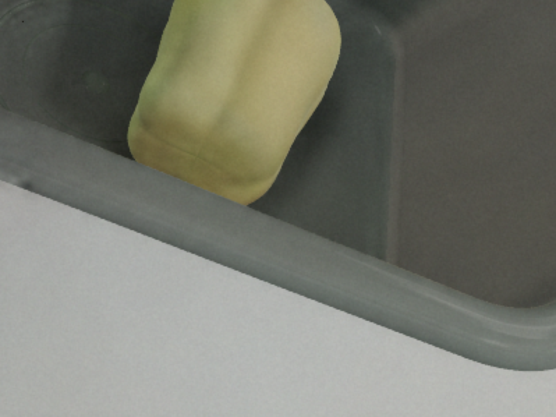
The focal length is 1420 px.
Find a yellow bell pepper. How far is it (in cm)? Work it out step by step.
Location: (223, 43)
Edges: (159, 47), (314, 110)
Span in pixels = √((314 − 159)² + (110 − 47)²) = 167 px
True span ≈ 4.3 cm
Distance from the camera = focal length × true span / span in pixels = 1420 × 4.3 / 167 = 36.6 cm
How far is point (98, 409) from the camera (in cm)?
23.7
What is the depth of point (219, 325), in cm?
26.1
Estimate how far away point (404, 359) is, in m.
0.279
